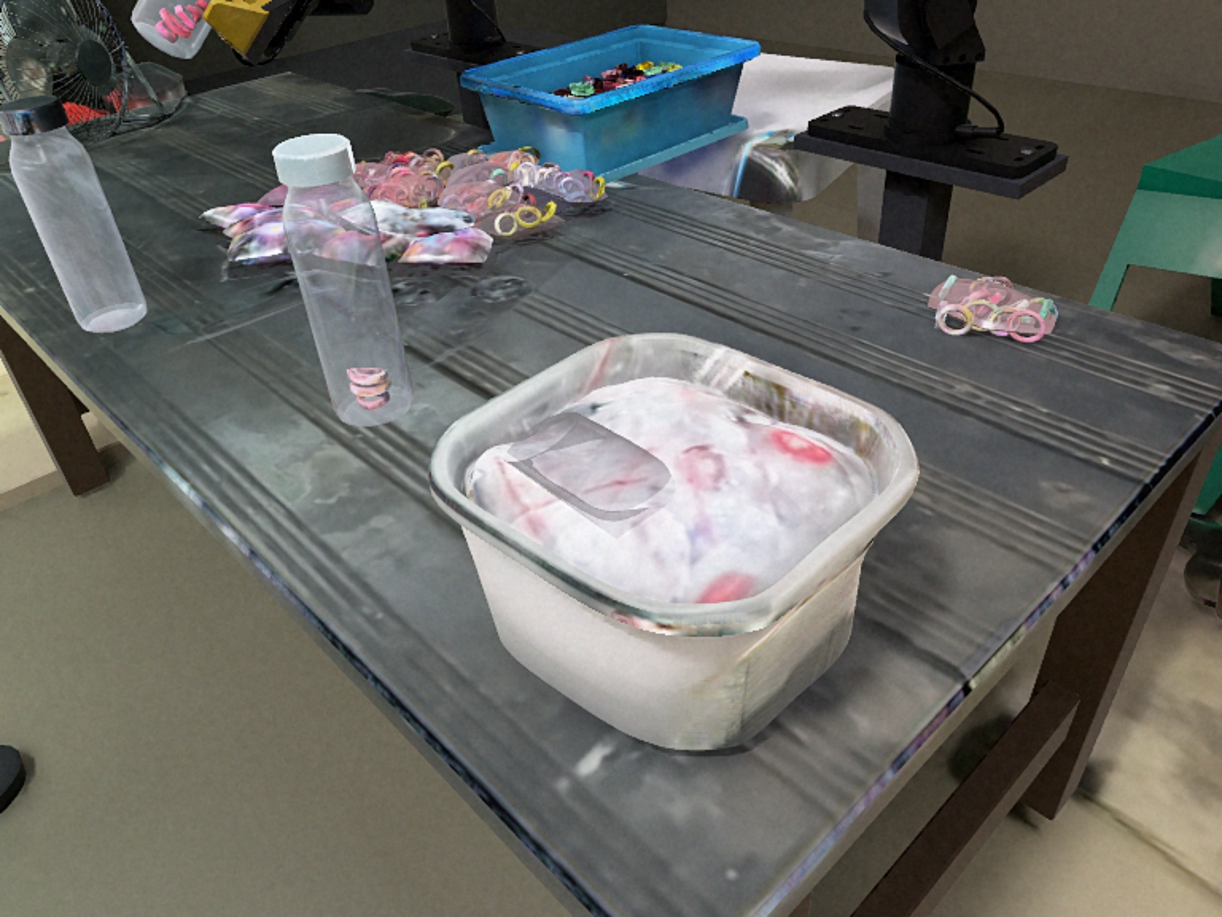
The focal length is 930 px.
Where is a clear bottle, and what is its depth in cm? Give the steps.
Position in the image: (85, 250)
Endpoints: (38, 133), (117, 330)
Span in pixels = √((117 − 38)² + (330 − 133)²) = 212 px
Physical span ≈ 12.9 cm
Depth = focal length × physical span ÷ span in pixels = 930 × 12.9 ÷ 212 = 56.6 cm
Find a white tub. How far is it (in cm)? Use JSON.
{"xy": [710, 690], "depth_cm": 30.0}
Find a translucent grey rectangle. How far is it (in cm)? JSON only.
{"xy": [552, 454], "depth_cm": 32.6}
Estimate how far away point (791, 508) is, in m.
0.32
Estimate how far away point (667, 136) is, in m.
0.86
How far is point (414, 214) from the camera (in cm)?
72.0
